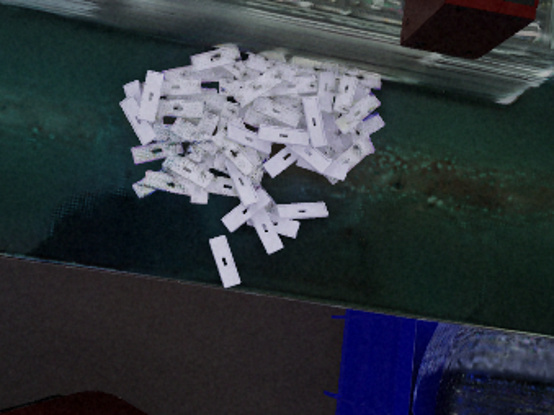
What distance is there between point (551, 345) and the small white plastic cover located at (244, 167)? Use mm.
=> 714 mm.
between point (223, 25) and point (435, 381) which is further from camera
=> Point (435, 381).
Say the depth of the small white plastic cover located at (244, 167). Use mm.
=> 676 mm.
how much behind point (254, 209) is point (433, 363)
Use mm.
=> 692 mm.
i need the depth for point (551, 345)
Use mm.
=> 1249 mm.
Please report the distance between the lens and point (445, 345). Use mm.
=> 1348 mm.
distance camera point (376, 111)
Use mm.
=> 710 mm.
